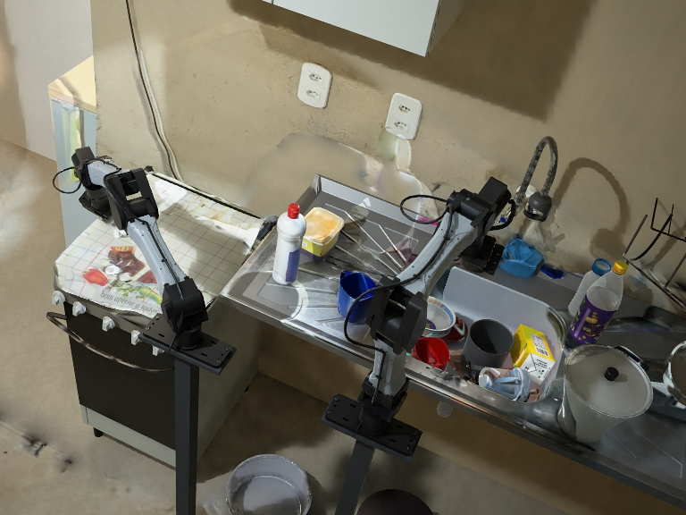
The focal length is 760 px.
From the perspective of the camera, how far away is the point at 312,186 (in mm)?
2202

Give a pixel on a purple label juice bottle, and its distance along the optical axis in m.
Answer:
(610,289), 1.759 m

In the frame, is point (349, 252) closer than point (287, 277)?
No

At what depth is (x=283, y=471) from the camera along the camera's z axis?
2583 mm

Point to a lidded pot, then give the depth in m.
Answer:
[606,367], 1.645 m

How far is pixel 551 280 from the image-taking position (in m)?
2.074

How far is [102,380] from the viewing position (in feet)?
7.544

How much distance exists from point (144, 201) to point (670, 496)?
52.54 inches

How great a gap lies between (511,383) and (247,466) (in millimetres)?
1082

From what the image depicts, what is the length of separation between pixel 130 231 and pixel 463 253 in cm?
75.1

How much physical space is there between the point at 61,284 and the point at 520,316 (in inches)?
48.39

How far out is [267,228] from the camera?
2255mm

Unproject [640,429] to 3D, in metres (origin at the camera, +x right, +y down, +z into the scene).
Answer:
(0.690, 0.398, 1.761)

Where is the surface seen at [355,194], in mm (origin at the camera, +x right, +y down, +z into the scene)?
(35, -181, 2185)

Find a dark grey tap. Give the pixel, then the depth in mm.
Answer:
(536, 206), 1733 mm

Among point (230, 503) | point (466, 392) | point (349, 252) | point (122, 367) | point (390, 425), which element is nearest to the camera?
point (390, 425)

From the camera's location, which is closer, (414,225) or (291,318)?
(291,318)

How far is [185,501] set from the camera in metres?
2.198

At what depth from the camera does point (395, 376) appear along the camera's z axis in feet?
4.873

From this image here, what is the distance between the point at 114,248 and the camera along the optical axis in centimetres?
208.1
